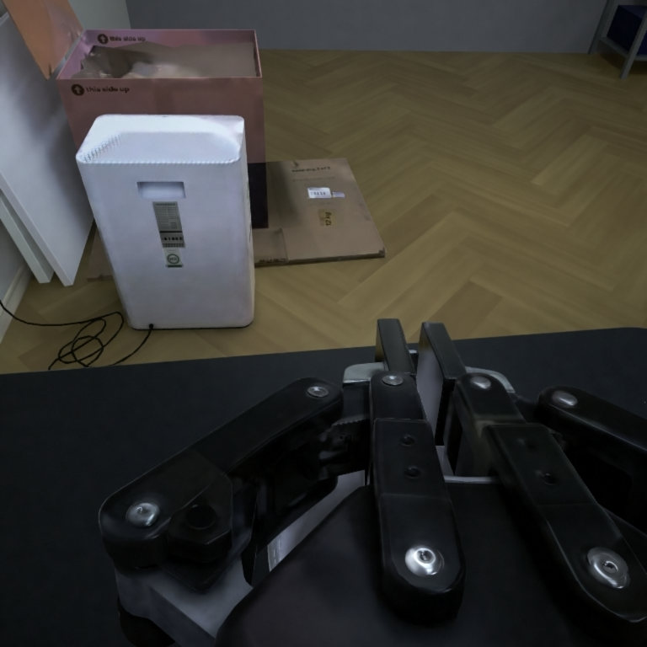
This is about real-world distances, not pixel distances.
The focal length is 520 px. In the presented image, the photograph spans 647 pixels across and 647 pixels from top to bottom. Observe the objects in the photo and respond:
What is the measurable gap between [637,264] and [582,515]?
1.940m

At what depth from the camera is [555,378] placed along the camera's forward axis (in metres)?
0.383

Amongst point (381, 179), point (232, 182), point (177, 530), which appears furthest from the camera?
point (381, 179)

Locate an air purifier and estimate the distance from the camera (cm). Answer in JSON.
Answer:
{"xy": [184, 168], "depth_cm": 110.2}

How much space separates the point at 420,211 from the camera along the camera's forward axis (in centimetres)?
191.2

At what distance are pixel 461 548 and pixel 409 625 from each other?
0.041ft

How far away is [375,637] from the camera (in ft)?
0.227

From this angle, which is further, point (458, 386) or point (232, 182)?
point (232, 182)

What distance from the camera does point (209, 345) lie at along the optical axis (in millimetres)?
1402

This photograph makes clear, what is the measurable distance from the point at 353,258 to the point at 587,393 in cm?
157.4

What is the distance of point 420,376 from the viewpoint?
0.539 ft

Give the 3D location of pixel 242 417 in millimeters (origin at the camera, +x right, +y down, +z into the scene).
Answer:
(-17, 20, 110)

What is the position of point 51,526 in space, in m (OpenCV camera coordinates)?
(-0.152, 0.114, 0.292)

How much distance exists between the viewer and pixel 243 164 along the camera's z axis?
47.61 inches

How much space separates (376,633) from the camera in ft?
0.229

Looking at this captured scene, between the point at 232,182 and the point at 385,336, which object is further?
the point at 232,182

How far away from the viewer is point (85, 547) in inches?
11.22
